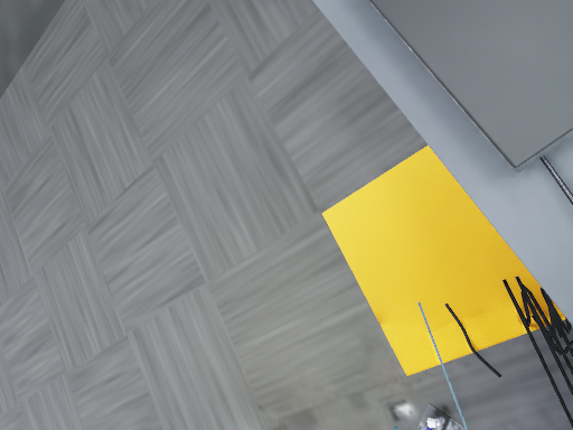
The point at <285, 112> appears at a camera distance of 148 cm.
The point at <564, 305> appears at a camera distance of 44 cm.
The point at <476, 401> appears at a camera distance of 119 cm.
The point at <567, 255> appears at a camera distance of 44 cm.
